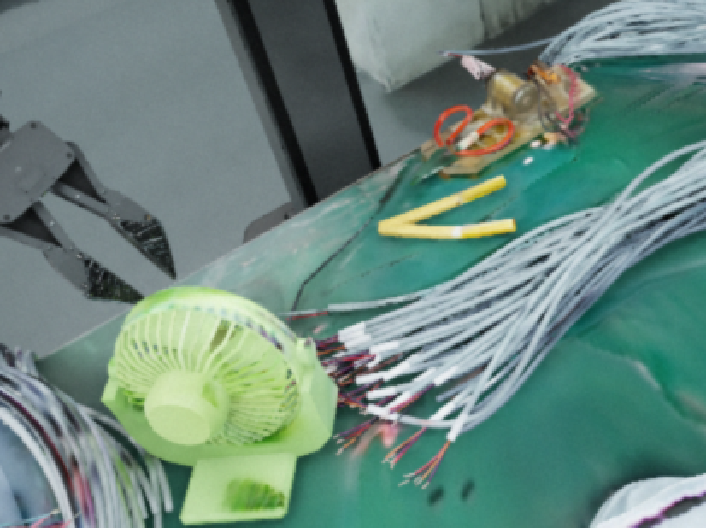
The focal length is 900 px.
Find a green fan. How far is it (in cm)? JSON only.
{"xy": [243, 455], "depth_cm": 77.0}
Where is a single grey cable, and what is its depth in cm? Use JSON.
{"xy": [335, 310], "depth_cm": 88.2}
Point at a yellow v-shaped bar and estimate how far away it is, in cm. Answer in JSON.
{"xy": [402, 221], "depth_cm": 96.2}
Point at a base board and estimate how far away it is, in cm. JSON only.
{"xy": [510, 88], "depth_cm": 105.9}
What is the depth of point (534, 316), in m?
0.808
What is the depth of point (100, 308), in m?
2.072
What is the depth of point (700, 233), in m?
0.902
